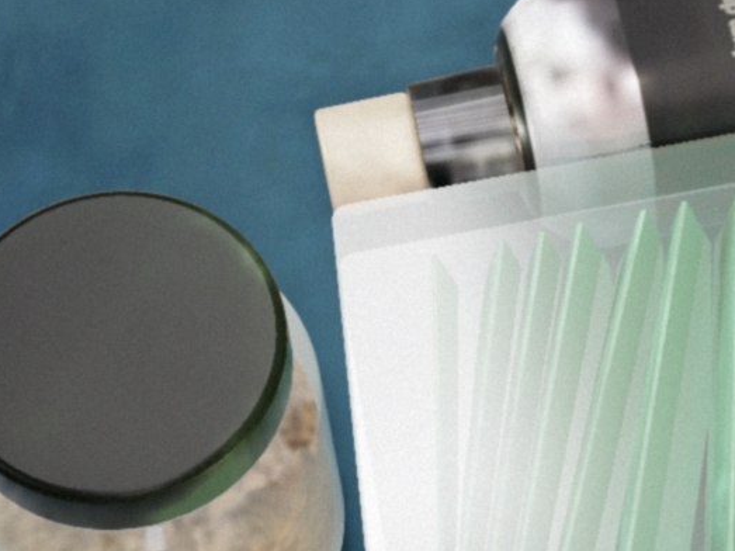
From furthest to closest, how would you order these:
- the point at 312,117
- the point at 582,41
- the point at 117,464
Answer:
1. the point at 312,117
2. the point at 582,41
3. the point at 117,464

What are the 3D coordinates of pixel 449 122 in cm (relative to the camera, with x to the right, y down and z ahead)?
(1.8, -3.3, 89.8)

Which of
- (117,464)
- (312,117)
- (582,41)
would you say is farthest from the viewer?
(312,117)

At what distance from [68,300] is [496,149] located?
0.387 feet

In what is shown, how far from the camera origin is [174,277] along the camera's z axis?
0.826 m

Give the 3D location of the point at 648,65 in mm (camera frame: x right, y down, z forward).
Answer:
(60, -45, 884)

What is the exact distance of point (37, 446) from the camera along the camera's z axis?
81.0cm

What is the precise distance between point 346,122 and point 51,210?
0.297ft

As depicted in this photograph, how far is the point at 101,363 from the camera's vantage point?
81.8cm

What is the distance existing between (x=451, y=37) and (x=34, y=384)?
17.9 centimetres

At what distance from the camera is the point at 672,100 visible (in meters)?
0.882

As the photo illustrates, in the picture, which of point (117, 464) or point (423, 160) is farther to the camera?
point (423, 160)

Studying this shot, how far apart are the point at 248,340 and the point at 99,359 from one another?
29 millimetres

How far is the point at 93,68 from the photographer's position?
95.9 cm

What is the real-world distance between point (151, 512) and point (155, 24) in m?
0.185

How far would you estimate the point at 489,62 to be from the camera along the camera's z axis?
95.2cm

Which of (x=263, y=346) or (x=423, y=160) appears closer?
(x=263, y=346)

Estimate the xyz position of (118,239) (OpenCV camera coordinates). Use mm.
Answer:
(-49, -7, 831)

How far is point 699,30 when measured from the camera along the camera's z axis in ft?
2.912

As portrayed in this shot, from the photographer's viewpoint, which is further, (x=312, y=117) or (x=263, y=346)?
(x=312, y=117)

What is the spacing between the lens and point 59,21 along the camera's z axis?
96.6cm

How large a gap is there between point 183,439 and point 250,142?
0.151 m

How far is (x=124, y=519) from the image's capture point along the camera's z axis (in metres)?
0.812
